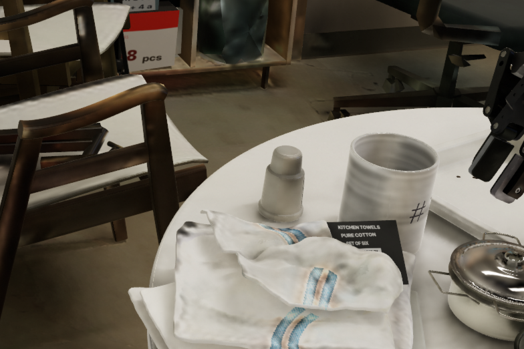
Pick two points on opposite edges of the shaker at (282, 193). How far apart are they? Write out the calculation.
Real size ≈ 4.9 cm
Opposite edges: (278, 221), (285, 174)
Apparent size = √((285 − 278)² + (221 − 174)²) = 48 px
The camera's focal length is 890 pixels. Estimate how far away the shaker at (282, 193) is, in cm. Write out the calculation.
Distance from the camera = focal length × real size / apparent size = 890 × 4.9 / 48 = 90.9 cm
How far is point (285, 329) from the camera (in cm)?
67.4
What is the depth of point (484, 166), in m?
0.73
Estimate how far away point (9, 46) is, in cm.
224.2
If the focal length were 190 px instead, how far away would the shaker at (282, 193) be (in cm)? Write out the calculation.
Distance from the camera = focal length × real size / apparent size = 190 × 4.9 / 48 = 19.4 cm
